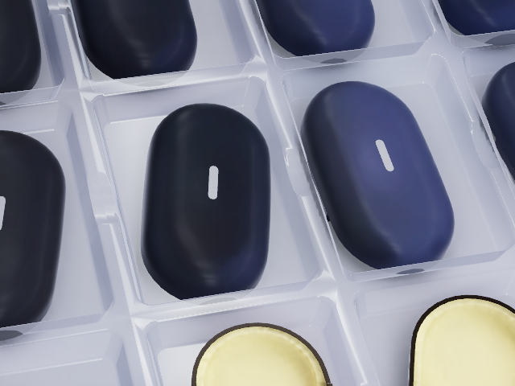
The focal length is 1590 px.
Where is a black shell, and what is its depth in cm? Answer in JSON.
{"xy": [187, 198], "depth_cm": 55.6}
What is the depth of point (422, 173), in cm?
57.6
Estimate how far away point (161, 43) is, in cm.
60.3
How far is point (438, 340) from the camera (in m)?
0.543
